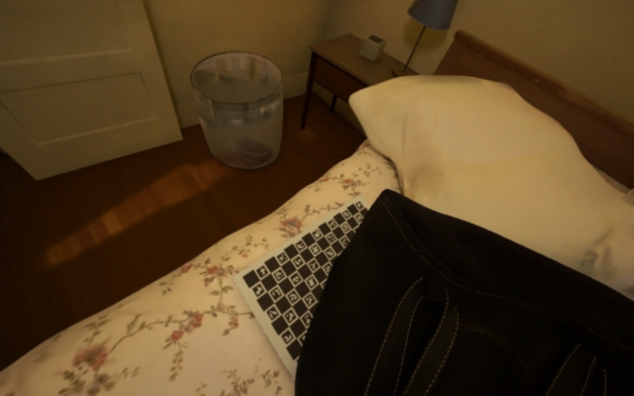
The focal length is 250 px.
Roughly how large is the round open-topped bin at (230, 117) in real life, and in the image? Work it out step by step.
Real size ~ 63.5 cm
Edge pixels: (236, 51), (236, 168)
Size in pixels = 168 - 51 = 117 px
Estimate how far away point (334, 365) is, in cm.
29.1
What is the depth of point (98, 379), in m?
0.315
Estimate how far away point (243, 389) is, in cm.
34.9
